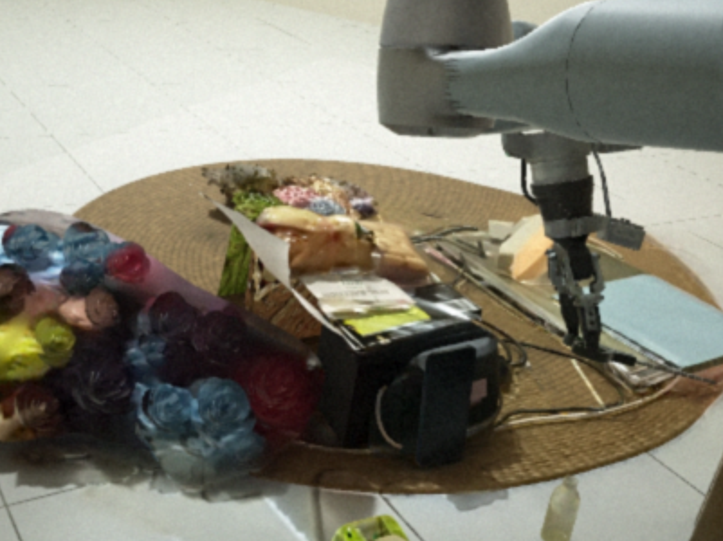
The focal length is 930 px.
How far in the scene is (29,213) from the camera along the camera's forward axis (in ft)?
4.96

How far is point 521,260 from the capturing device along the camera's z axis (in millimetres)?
1814

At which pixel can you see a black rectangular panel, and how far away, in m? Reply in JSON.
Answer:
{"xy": [449, 370], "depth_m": 1.262}

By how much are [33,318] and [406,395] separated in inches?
20.32

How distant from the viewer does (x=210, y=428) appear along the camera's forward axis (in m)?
1.21

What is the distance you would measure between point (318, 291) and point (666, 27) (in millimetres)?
880

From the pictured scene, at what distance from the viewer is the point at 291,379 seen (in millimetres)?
1285

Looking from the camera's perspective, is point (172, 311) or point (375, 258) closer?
point (172, 311)

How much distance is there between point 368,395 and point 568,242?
402mm

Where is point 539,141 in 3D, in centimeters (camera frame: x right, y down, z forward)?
(19.1, -13.8, 99.4)

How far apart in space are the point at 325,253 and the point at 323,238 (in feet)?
0.07

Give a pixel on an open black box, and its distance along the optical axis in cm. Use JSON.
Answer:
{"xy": [365, 345], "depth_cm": 125.7}

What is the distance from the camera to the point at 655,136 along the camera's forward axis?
0.52 m

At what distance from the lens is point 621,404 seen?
4.950ft

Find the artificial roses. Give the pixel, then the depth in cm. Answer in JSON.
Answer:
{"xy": [206, 453], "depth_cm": 121.7}

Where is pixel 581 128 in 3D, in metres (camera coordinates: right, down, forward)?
(0.132, -0.085, 0.559)

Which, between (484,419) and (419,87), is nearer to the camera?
(419,87)

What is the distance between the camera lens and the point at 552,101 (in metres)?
0.56

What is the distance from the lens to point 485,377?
4.402 feet

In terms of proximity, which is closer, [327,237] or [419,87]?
[419,87]
